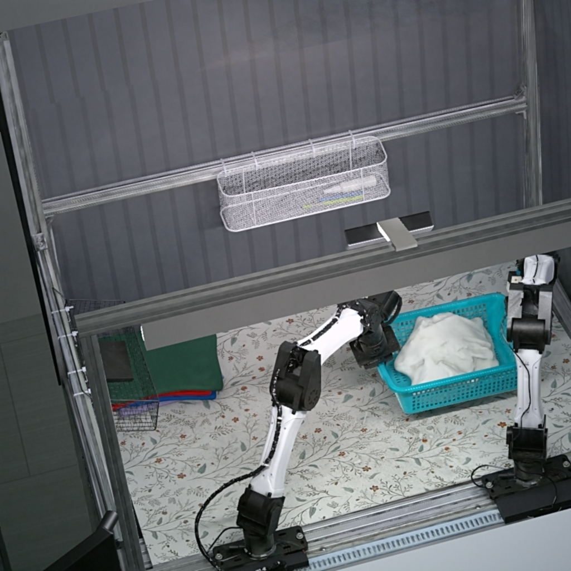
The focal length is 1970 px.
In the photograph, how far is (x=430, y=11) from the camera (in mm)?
4459

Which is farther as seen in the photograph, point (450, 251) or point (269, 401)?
point (269, 401)

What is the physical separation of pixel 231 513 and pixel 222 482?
3.96 inches

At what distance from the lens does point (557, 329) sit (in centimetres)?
470.3

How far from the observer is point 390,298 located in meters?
4.34

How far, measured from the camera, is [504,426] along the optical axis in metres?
4.47

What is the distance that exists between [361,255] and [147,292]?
1365 mm

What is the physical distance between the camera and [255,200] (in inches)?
182.16

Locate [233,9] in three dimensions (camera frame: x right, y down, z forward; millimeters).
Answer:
(-113, -608, 4324)

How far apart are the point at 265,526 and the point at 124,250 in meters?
0.84

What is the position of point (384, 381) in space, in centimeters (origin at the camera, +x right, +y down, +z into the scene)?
(23.3, 22.6, 462.3)

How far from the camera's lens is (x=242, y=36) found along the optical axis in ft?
14.36

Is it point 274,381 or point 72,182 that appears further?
point 72,182

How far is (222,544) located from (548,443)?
77.5 centimetres

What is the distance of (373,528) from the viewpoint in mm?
4270

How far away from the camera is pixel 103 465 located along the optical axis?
155.46 inches
